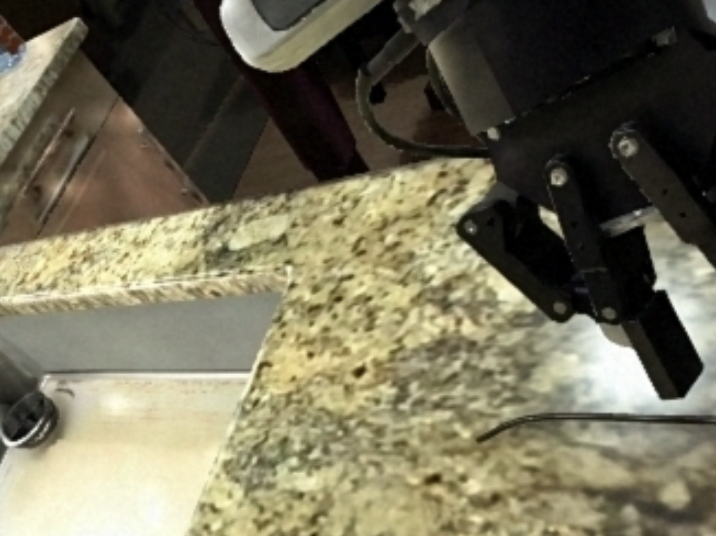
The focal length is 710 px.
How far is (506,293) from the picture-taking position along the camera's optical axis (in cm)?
45.8

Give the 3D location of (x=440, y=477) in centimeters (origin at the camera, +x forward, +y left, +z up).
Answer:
(39.1, -4.5, -11.9)

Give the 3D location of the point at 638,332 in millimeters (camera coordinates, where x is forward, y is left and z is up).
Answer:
(279, -102, -27)

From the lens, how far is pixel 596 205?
26.5 centimetres

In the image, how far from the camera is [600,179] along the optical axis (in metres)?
0.259

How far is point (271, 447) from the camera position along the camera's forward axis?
1.512ft

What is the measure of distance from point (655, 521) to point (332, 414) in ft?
0.654

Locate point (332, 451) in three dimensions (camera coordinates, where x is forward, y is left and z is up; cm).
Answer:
(43.6, 1.6, -11.7)

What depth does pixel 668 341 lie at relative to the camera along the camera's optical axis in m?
0.285

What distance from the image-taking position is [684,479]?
336mm

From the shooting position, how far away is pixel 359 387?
0.461 meters

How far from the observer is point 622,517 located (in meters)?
0.336

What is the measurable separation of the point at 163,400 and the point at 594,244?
630 millimetres

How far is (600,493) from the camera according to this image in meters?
0.348
